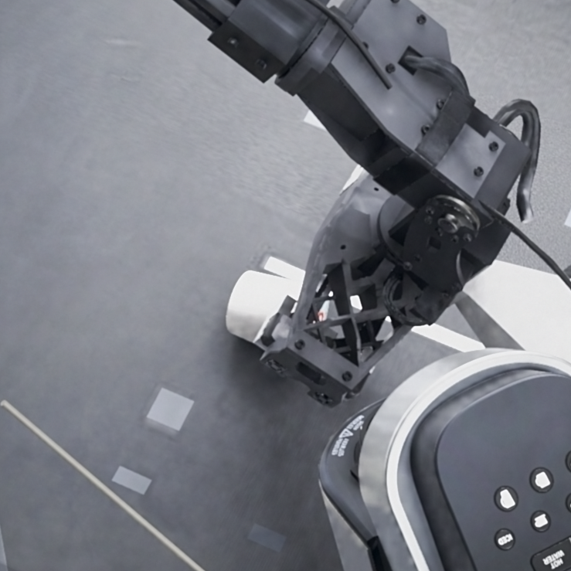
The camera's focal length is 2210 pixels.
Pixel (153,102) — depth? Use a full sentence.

From where the picture was taken, pixel (153,102) is about 4.4 ft away.

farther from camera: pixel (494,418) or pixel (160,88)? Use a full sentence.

Comparing pixel (494,418) with pixel (160,88), the object at greater depth is pixel (160,88).

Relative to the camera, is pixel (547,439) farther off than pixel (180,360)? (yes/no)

no

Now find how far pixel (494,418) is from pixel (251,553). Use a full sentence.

Measured in 3D, the distance from pixel (251,553) to pixel (494,418) is 1.3 ft.

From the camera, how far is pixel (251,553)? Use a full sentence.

Seen from the camera, pixel (251,553) lies at a depth of 3.9 ft.

